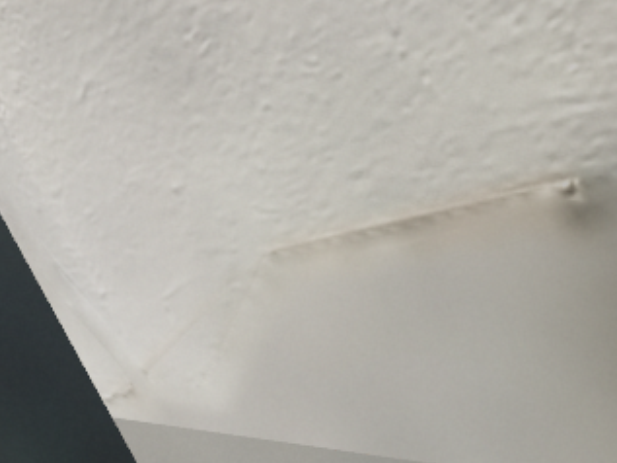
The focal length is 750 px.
**Report the depth value at pixel (345, 69). Give it in mm. Tell me briefly.**
About 429mm from the camera.

**please estimate depth for pixel (392, 2)
Give it in mm. Answer in a sentence.**
That's 395mm.

**Which lies at a shorter distance from the camera: pixel (616, 214) or pixel (240, 207)? Answer in a sentence.**
It's pixel (616, 214).

**Distance between pixel (423, 205) and pixel (616, 214) please
Give it in mm. Tell me briefly.**
110mm

**Please estimate how far pixel (384, 123) lies from pixel (524, 197). Give it in mm. Answer in a sentence.**
It comes to 90mm.

**Find out if pixel (384, 123) is farther than 1000mm from the camera**
no

**What depth does the camera see pixel (423, 205) at (mm)? Tell me briefly.**
About 449mm.

